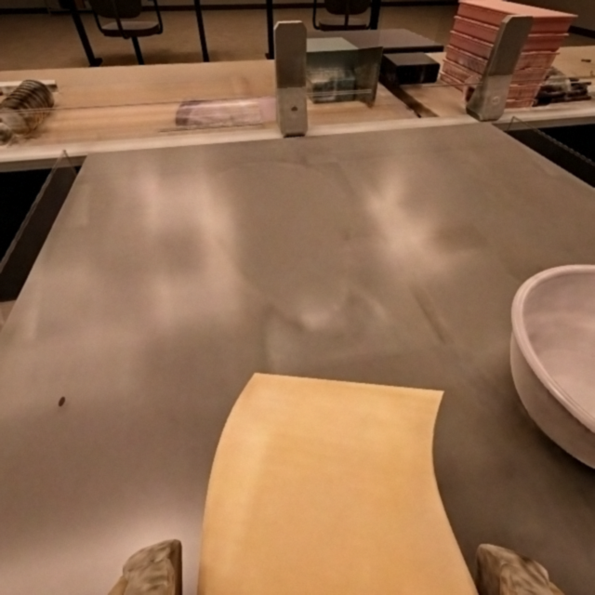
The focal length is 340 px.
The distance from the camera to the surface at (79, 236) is 13.0 inches.
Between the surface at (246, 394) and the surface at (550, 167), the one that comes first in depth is the surface at (246, 394).
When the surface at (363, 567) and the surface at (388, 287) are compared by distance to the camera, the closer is the surface at (363, 567).
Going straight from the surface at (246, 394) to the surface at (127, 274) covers 8.7 inches.
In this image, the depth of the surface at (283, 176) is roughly 16.4 inches.
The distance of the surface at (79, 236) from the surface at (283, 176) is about 9.2 inches.
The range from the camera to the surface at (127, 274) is 11.5 inches.
